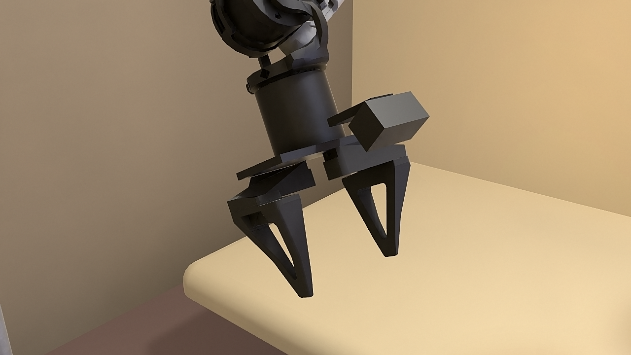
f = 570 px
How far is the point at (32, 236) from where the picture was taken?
1.86m

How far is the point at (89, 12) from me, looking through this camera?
1.85m

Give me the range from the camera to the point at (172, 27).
2.10m

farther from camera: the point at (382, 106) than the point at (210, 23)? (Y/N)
N

